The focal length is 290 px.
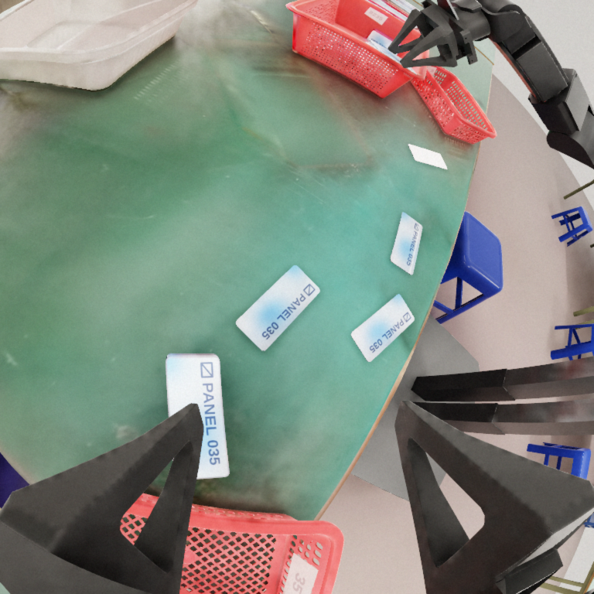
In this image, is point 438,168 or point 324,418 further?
point 438,168

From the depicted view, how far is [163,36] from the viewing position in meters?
0.28

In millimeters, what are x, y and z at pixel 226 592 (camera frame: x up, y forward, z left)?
(-281, 173, 67)

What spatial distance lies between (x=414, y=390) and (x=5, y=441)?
0.97 m

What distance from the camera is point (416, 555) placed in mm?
950

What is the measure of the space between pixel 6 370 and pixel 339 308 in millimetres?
329

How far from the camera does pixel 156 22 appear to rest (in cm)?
22.1

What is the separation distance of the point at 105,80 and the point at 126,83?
38 mm

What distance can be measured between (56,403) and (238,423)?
161 mm

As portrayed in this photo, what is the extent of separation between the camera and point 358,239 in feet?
1.05

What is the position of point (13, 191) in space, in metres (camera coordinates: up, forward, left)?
(0.113, 0.197, 0.304)

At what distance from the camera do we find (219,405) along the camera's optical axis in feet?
0.59

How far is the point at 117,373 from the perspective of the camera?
0.673 feet

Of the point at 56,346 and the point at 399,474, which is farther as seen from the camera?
the point at 399,474

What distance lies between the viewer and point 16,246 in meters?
0.19

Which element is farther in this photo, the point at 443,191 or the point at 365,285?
the point at 443,191

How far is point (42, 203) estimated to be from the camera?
209 millimetres
